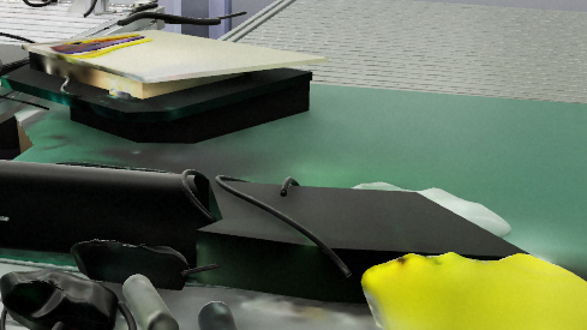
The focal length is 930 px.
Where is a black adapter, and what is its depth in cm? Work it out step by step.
Location: (72, 293)
Edges: (1, 297), (117, 309)
Apparent size = sqrt((117 - 1)^2 + (309 - 297)^2) = 117 px
Real size: about 9.2 cm
Distance = focal length * real size / apparent size = 930 * 9.2 / 117 = 73.1 cm
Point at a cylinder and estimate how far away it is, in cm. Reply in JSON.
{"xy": [151, 311], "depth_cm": 66.9}
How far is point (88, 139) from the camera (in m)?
1.106
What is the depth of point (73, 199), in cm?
80.5
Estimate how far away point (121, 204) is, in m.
0.799
